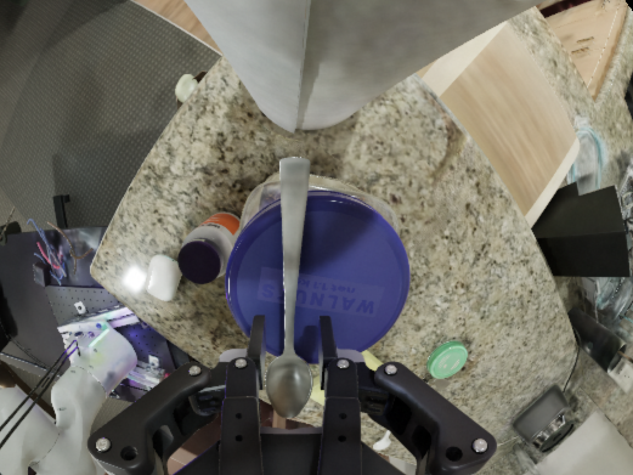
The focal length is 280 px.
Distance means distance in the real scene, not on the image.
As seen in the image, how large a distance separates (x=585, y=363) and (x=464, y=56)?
0.959 metres

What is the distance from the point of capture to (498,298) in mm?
387

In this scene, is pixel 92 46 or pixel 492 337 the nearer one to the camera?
pixel 492 337

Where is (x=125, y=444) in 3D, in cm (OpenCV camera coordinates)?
(-5.7, 6.4, 5.7)

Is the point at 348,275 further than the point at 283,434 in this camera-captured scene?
Yes

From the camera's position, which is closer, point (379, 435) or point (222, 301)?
point (222, 301)

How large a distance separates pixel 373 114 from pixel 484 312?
340 millimetres

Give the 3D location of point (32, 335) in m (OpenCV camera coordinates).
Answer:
(-1.004, 0.348, 0.600)

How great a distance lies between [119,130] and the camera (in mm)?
1118

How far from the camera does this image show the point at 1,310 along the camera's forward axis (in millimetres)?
564

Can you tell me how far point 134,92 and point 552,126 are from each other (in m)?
1.593

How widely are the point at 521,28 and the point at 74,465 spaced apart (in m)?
1.176

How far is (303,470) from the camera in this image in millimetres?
62

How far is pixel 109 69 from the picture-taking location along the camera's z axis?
39.91 inches

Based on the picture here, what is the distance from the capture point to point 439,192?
0.332 metres

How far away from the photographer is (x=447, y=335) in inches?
15.64

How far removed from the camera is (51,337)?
605 mm
